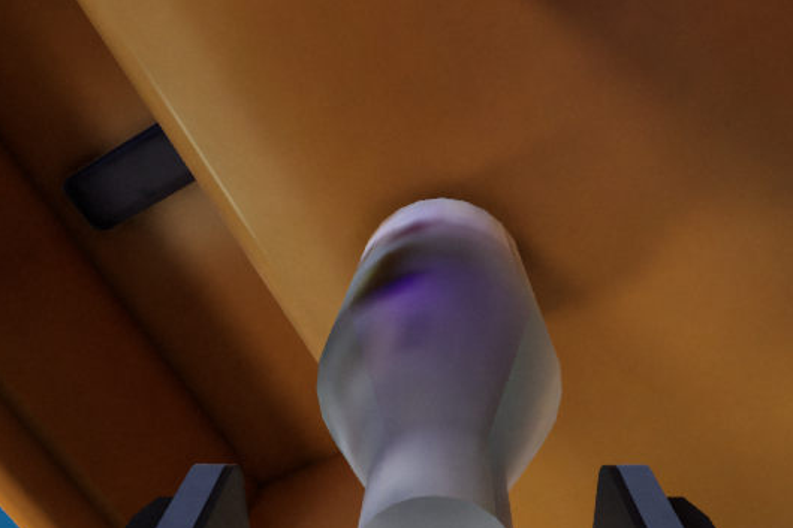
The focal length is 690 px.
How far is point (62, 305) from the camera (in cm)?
39.8
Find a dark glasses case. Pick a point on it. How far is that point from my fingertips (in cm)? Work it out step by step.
Where the fingertips would meet: at (420, 518), depth ~ 11.3 cm
Dark glasses case: at (106, 189), depth ~ 40.5 cm
Ahead = object depth - fingertip depth = 40.5 - 11.3 = 29.2 cm
Right of the fingertips ~ -18.7 cm
Down from the fingertips ~ -11.1 cm
Distance = sqrt(ahead**2 + right**2 + down**2) = sqrt(29.2**2 + (-18.7)**2 + (-11.1)**2) = 36.4 cm
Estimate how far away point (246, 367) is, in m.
0.47
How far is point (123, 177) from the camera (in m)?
0.40
